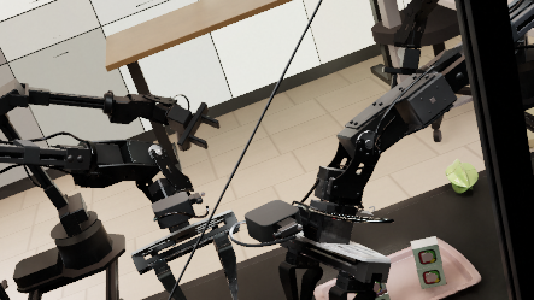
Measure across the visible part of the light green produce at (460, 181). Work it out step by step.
Physical size ≈ 4.6 cm
Edges: (453, 188), (473, 169)
Size in pixels = √((473 - 453)² + (188 - 169)²) = 28 px
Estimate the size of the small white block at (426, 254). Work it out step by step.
Physical size ≈ 4.2 cm
Edges: (423, 238), (429, 267)
Size in pixels = √((429 - 423)² + (267 - 238)²) = 30 px
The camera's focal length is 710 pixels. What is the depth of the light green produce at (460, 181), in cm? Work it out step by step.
Depth = focal length · physical size / size in pixels = 710 · 4.6 / 28 = 116.6 cm
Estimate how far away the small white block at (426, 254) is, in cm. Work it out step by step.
Depth = focal length · physical size / size in pixels = 710 · 4.2 / 30 = 99.4 cm
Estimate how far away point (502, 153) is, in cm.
40.3
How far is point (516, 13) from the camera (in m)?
0.76
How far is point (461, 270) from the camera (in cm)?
104.3
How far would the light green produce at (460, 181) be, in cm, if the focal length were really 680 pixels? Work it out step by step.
Depth = focal length · physical size / size in pixels = 680 · 4.6 / 28 = 111.7 cm
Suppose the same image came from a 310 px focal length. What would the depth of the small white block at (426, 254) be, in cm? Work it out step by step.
Depth = focal length · physical size / size in pixels = 310 · 4.2 / 30 = 43.4 cm
